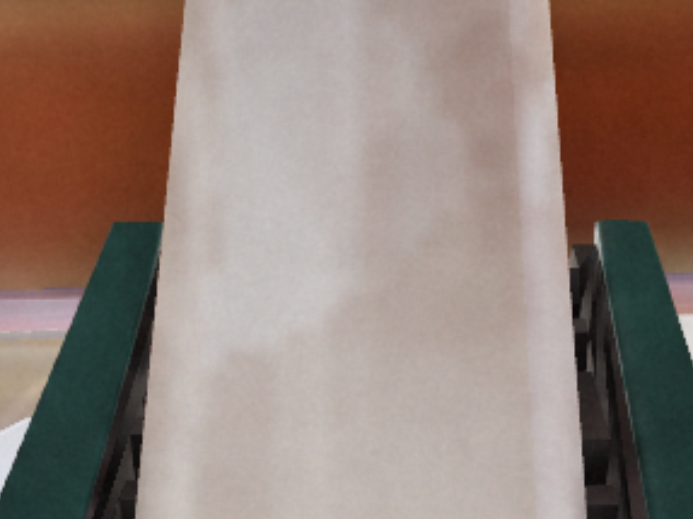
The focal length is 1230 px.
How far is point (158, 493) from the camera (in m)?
0.074
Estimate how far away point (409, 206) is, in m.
0.082
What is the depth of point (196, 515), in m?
0.072
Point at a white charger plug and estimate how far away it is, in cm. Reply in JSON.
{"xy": [397, 450], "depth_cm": 7.4}
